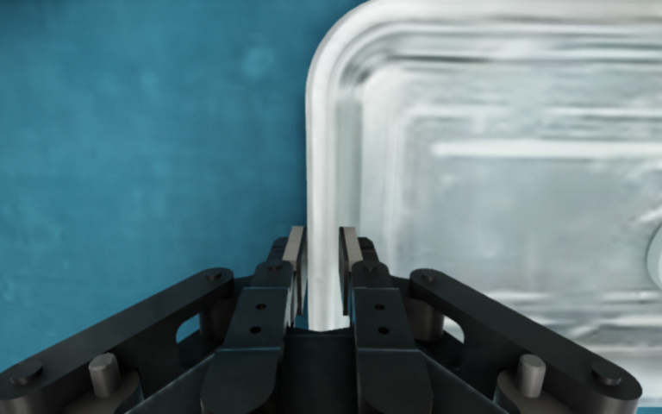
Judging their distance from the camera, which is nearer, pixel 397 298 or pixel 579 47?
pixel 397 298

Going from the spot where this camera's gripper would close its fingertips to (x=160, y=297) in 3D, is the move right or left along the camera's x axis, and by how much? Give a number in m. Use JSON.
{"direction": "left", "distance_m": 0.044}

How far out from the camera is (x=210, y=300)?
103mm

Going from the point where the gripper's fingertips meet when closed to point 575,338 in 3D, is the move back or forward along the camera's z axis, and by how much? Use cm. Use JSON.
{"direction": "forward", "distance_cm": 3.7}

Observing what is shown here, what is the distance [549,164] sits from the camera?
162 mm

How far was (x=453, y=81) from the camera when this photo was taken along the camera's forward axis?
150 millimetres

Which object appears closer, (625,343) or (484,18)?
(484,18)

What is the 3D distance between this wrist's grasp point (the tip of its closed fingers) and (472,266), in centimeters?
7.8

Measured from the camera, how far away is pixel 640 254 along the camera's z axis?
0.177 m

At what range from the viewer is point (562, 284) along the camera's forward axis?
18.2 centimetres

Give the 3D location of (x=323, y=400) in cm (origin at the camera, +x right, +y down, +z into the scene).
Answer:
(-0.1, 3.6, 6.7)

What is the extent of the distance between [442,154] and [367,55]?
5.4 centimetres

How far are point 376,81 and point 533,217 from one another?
3.89 inches

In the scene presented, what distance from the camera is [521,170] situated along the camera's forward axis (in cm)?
16.3

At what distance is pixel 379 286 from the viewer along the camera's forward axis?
4.15 inches

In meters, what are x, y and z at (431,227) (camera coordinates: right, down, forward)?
(0.048, 0.010, 0.171)

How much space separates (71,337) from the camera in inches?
3.24

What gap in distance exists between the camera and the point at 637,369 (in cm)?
19.1

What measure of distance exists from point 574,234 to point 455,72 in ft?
0.324

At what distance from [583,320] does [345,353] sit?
0.172 meters

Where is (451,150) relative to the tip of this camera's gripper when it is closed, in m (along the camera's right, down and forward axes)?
(0.057, -0.045, 0.004)

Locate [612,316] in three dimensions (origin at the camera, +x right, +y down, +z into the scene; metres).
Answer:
(0.148, 0.058, 0.188)

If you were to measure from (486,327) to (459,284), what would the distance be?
2.0 centimetres

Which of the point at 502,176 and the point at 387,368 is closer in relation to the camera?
the point at 387,368

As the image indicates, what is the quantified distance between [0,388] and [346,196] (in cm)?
12.4

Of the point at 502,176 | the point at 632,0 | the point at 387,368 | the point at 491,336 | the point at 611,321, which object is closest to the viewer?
the point at 387,368

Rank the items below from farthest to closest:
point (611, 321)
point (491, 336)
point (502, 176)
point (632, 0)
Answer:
point (611, 321) > point (502, 176) > point (632, 0) > point (491, 336)
